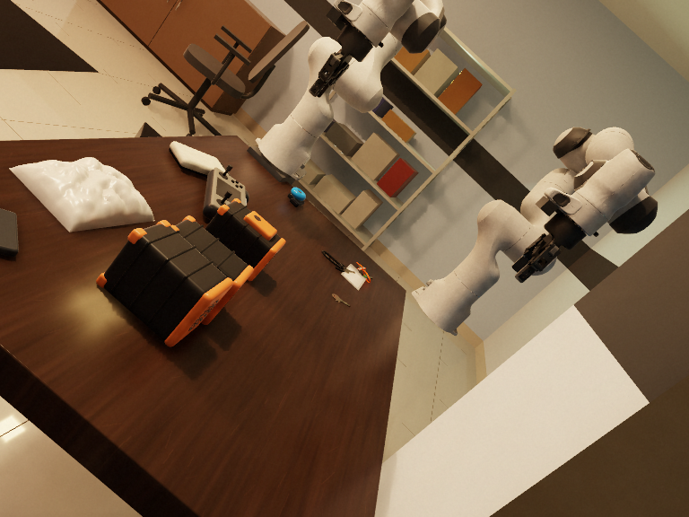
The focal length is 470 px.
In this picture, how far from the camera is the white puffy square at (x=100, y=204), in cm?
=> approximately 67.6 cm
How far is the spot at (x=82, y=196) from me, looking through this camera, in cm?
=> approximately 65.6 cm
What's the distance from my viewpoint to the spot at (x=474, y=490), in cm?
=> approximately 54.8 cm
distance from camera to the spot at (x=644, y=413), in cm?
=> approximately 40.4 cm
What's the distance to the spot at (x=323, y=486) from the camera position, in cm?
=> approximately 61.1 cm
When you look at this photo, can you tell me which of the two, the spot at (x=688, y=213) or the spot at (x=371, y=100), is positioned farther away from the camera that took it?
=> the spot at (x=371, y=100)
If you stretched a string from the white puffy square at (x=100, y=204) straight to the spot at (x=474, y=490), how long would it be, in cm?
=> approximately 62.0 cm
